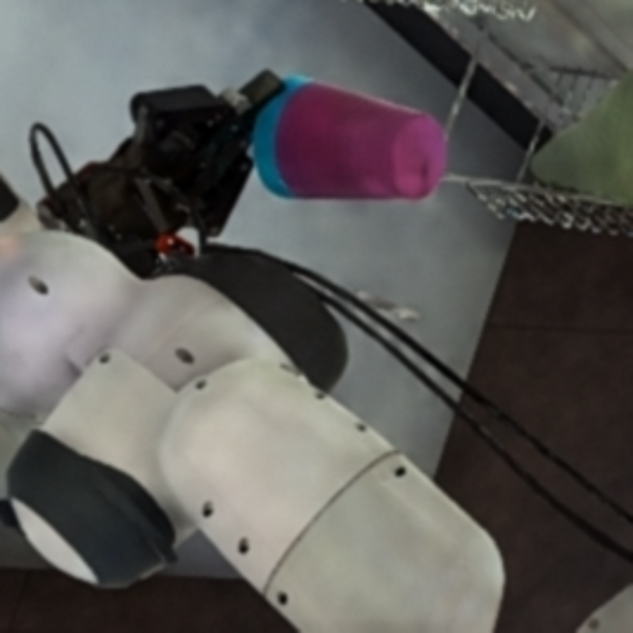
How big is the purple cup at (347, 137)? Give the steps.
True size ≈ 12.3 cm
Edges: (254, 136), (445, 140)
Size in the image = √((445 - 254)² + (140 - 136)²) = 191 px
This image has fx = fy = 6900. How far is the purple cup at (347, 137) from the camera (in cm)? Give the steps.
Depth = focal length · true size / size in the image = 6900 · 12.3 / 191 = 444.3 cm
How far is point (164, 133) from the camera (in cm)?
439.6
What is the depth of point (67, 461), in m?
3.885
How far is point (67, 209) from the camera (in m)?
4.403
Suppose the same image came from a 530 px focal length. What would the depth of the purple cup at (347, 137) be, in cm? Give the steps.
Depth = focal length · true size / size in the image = 530 · 12.3 / 191 = 34.1 cm
